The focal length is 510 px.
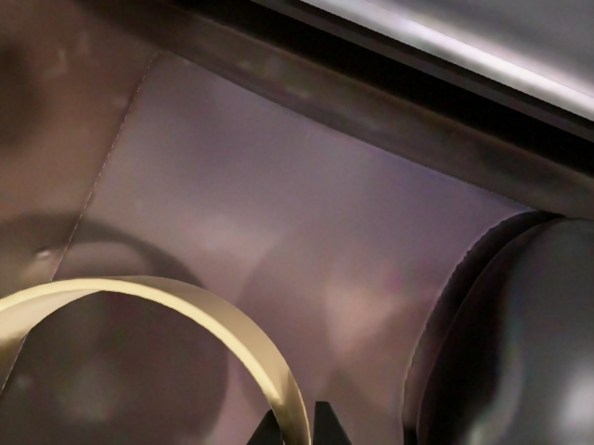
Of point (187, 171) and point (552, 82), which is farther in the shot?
point (187, 171)

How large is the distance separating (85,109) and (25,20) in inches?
1.62

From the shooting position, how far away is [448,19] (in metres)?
0.126

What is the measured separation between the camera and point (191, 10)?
185 millimetres

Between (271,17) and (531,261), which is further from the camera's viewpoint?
(271,17)

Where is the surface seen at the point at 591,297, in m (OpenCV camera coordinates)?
(0.082, 0.021, 0.141)

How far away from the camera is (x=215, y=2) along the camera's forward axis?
18.5 centimetres

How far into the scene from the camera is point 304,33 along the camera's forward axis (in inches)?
7.22

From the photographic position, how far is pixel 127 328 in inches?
6.79

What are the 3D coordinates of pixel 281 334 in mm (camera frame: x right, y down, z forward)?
(-5, 38, 171)

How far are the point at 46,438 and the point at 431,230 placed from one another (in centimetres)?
14.7

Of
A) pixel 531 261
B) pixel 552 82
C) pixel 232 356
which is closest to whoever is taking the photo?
pixel 552 82

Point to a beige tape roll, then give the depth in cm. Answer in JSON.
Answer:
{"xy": [260, 347], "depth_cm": 10.7}

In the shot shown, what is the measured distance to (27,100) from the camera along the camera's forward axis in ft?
0.604

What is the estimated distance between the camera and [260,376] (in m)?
0.096

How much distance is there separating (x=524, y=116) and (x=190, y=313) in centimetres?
14.0

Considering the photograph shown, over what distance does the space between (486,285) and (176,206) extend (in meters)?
0.105

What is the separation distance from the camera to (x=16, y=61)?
0.185m
